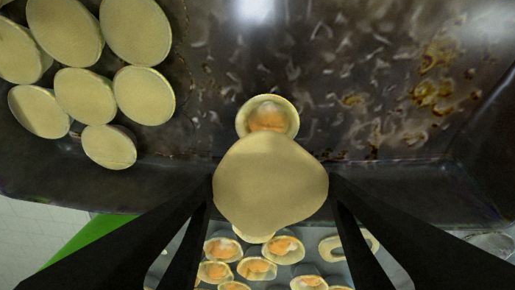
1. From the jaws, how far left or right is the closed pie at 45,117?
20 cm left
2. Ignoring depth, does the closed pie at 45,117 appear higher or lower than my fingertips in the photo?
Higher
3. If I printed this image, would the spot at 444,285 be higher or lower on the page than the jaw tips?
Lower
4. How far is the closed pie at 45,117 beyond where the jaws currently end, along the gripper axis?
Around 6 cm
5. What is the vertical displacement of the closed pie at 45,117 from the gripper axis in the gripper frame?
1 cm up
